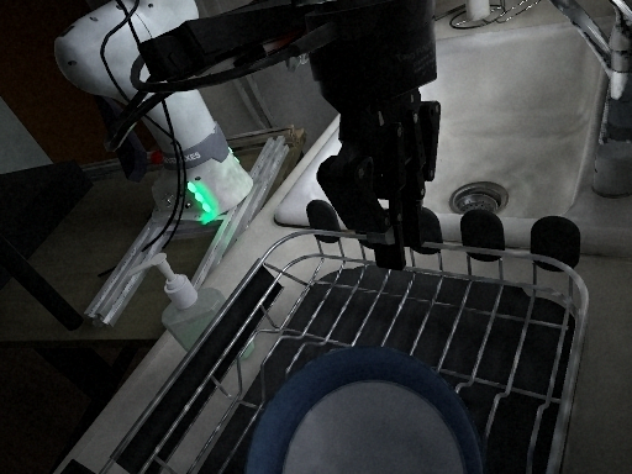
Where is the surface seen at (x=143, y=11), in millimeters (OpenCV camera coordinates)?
(-266, -348, 746)

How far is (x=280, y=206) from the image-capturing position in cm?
78.3

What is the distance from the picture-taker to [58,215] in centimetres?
123.4

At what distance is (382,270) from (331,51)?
1.176ft

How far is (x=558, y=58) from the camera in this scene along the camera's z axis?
3.139 ft

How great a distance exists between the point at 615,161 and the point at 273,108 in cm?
180.5

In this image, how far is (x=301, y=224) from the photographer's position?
749mm

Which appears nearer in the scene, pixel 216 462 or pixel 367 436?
pixel 367 436

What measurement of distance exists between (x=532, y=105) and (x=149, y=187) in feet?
3.012

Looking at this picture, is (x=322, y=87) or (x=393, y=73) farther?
(x=322, y=87)

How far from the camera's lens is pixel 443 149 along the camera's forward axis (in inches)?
43.57

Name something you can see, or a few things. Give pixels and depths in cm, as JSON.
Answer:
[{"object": "dish rack", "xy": [498, 353], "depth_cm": 46.1}, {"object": "chrome faucet spout", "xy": [593, 40], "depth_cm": 70.6}]

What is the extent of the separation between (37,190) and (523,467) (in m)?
1.231

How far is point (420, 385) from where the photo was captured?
364 millimetres

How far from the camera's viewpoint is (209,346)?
481 millimetres

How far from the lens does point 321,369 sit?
0.379m

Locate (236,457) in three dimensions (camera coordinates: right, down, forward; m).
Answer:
(-0.078, 0.215, 0.471)

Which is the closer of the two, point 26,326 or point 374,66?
point 374,66
